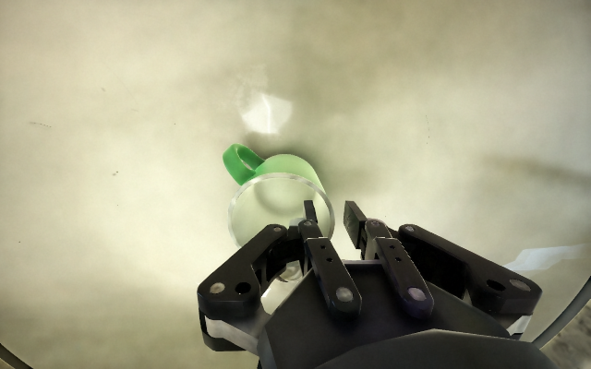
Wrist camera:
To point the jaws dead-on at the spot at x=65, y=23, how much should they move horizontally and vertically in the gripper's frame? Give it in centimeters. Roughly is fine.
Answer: To center the spot at x=65, y=23 on the tool axis, the gripper moves 18cm to the left and 13cm up.
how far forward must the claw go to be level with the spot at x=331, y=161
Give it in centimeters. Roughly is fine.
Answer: Projected onto the approach axis, the distance from the fingertips to the spot at x=331, y=161 comes to 6cm.
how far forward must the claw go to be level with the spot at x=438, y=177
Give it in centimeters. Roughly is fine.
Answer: Projected onto the approach axis, the distance from the fingertips to the spot at x=438, y=177 comes to 4cm.
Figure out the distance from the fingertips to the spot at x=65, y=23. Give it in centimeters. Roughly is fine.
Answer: The distance from the fingertips to the spot at x=65, y=23 is 22cm.
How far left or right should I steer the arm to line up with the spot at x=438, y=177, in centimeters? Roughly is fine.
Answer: In the left-right direction, the spot at x=438, y=177 is displaced from the claw by 12cm to the right.
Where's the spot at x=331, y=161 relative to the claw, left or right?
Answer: To reach the spot at x=331, y=161, the hand has to go right.
